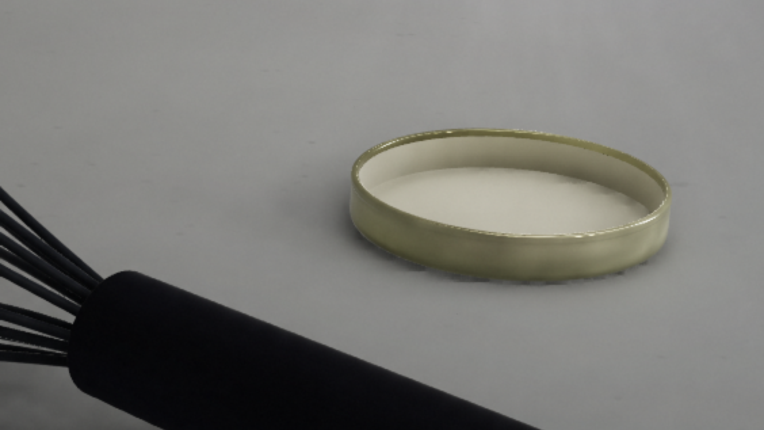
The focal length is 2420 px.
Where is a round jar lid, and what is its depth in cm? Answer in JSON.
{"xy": [539, 235], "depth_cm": 46.9}
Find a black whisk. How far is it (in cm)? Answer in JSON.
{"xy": [283, 375], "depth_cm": 36.2}
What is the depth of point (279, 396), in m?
0.36
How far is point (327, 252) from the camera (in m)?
0.48
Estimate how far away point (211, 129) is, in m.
0.55
